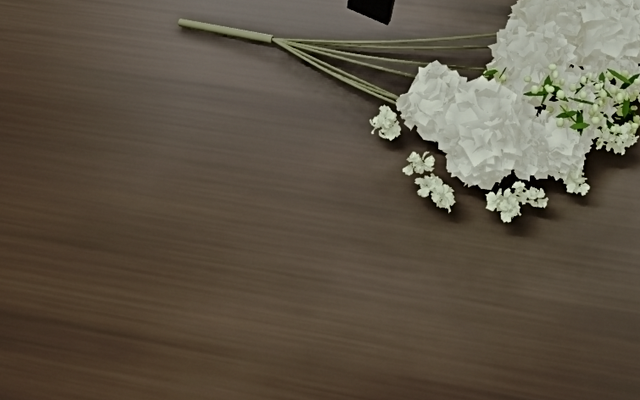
Tell me the distance from the viewpoint to pixel x=610, y=25. Answer in metres. Roughly is fine. Digits only.
0.79
For this image, determine the depth of pixel x=478, y=266. Answer in metres. Roughly is fine. Digits only.
0.76
How much distance separates the camera from pixel x=270, y=99 (metres)? Roughly is fine. Digits only.
0.86
how about pixel x=599, y=14, is it farther than 0.32m from the camera
Yes.
